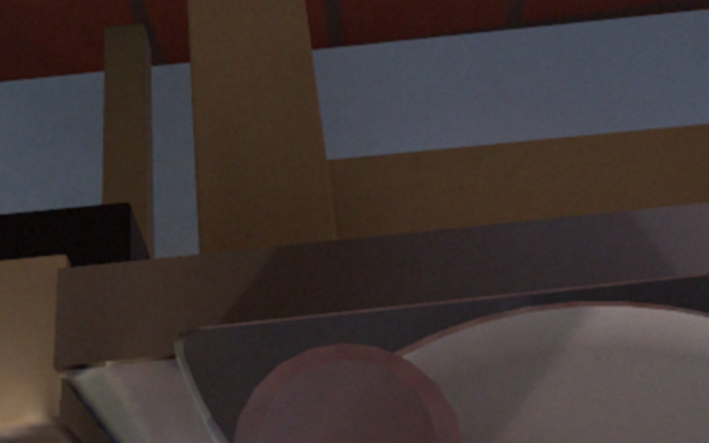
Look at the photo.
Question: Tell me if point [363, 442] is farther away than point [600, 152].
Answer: No

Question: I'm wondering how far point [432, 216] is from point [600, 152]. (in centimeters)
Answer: 7.5cm

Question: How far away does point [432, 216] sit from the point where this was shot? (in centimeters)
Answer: 33.3cm

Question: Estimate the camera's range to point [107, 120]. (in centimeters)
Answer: 101.3cm

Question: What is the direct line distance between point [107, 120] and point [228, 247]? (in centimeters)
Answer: 76.0cm

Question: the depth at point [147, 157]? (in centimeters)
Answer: 99.9cm

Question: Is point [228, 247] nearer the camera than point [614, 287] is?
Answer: No

